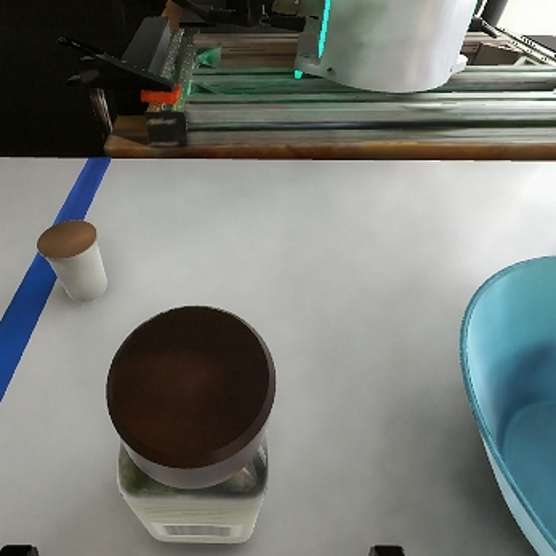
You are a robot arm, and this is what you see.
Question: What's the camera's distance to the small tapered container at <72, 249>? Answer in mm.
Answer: Approximately 211 millimeters

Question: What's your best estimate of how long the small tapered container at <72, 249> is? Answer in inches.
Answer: Approximately 2.1 inches

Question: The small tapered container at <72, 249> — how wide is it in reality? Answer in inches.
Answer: Approximately 1.2 inches

